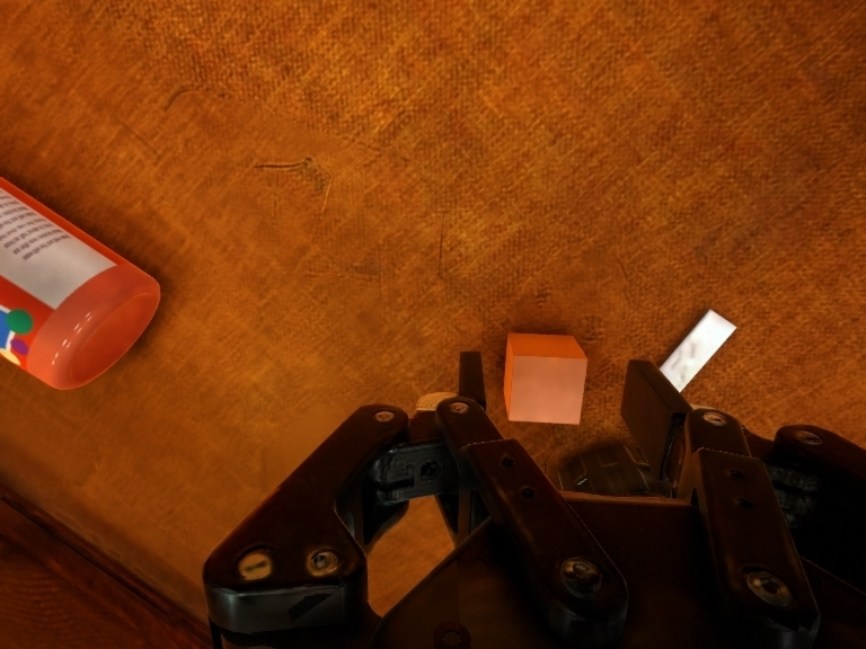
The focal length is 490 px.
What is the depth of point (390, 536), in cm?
22.8
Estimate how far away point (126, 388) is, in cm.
21.4
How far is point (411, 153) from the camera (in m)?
0.176
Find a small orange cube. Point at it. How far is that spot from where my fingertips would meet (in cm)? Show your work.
Where the fingertips would meet: pixel (547, 380), depth ≈ 16.8 cm
Small orange cube: pixel (558, 394), depth ≈ 17.2 cm
Forward = object depth - fingertip depth = 17.2 - 16.8 = 0.4 cm
Right of the fingertips ≈ 0.5 cm
Down from the fingertips ≈ 0.6 cm
Distance = √(forward² + right² + down²) = √(0.4² + 0.5² + 0.6²) = 0.9 cm
